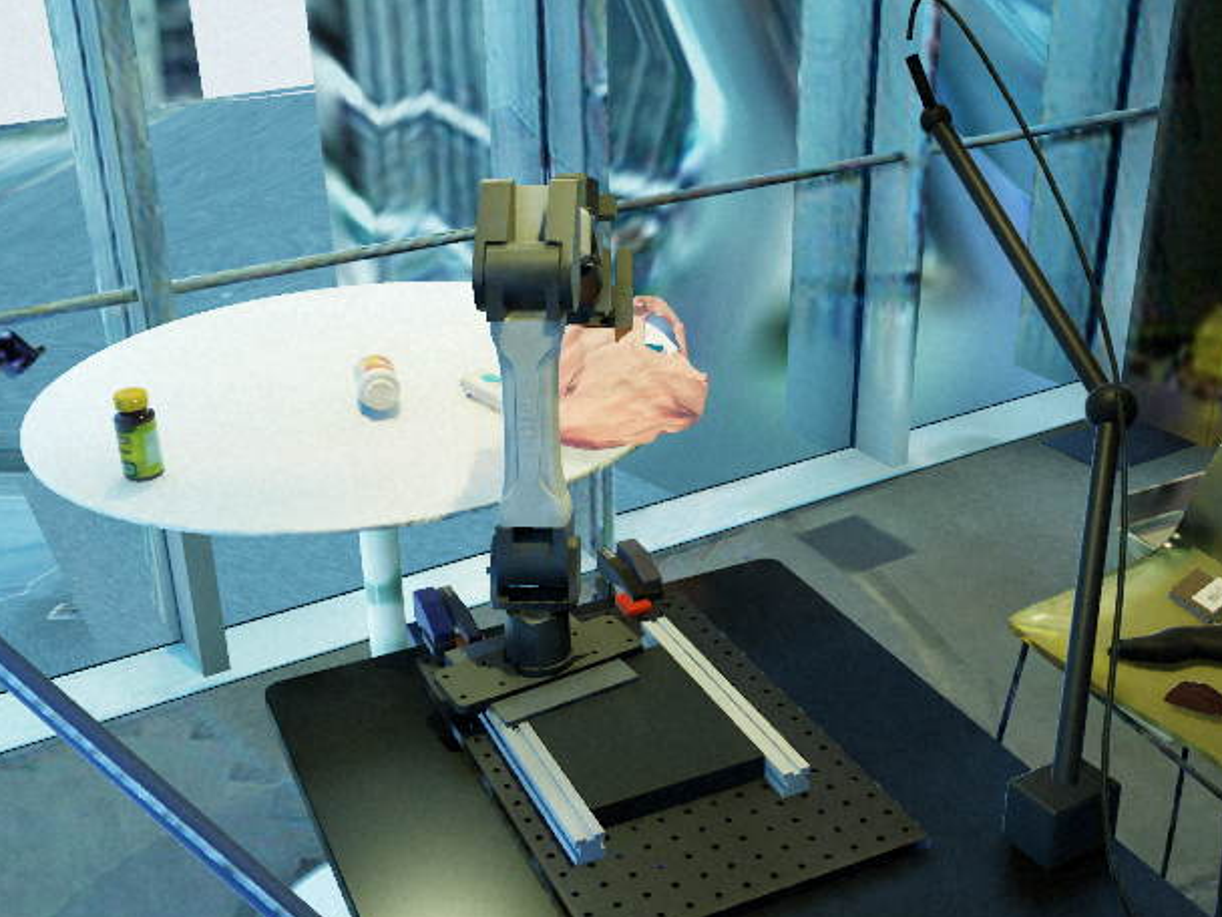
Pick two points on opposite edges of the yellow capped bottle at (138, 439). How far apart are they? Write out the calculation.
Real size ~ 9.0 cm
Edge pixels: (133, 410), (146, 482)
Apparent size = sqrt((146 - 133)**2 + (482 - 410)**2) = 73 px
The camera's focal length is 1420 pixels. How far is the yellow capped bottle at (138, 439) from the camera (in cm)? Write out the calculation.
Distance from the camera = focal length * real size / apparent size = 1420 * 9.0 / 73 = 175.1 cm
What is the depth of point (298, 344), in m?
2.138
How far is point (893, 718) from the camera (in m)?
1.350
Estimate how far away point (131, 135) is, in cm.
269.2
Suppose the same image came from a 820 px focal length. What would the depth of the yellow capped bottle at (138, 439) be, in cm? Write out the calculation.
Distance from the camera = focal length * real size / apparent size = 820 * 9.0 / 73 = 101.1 cm
